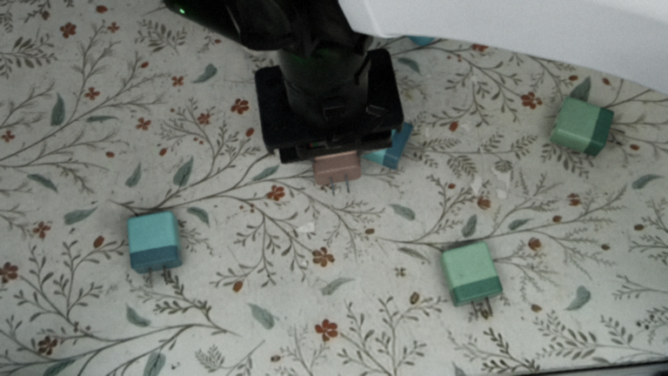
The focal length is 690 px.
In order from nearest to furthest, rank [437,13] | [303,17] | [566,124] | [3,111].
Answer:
1. [437,13]
2. [303,17]
3. [566,124]
4. [3,111]

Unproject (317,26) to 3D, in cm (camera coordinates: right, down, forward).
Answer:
(-0.8, -8.3, 35.7)

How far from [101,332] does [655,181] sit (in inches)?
20.16

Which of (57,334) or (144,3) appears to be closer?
(57,334)

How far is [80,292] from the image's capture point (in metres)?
0.605

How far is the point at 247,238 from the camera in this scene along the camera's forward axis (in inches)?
24.42

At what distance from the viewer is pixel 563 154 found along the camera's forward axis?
0.644 meters

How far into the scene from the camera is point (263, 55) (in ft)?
2.253

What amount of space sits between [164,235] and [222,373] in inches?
4.99

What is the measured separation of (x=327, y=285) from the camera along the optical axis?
1.982ft

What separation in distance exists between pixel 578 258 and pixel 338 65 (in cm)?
31.8

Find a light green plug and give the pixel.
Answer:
(460, 272)

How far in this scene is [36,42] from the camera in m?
0.695

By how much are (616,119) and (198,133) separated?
1.301ft

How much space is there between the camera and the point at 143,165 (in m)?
0.647

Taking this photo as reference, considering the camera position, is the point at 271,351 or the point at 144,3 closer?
the point at 271,351

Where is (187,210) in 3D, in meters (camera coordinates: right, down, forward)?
(-0.134, 0.020, 0.631)

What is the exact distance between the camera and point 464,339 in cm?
58.6
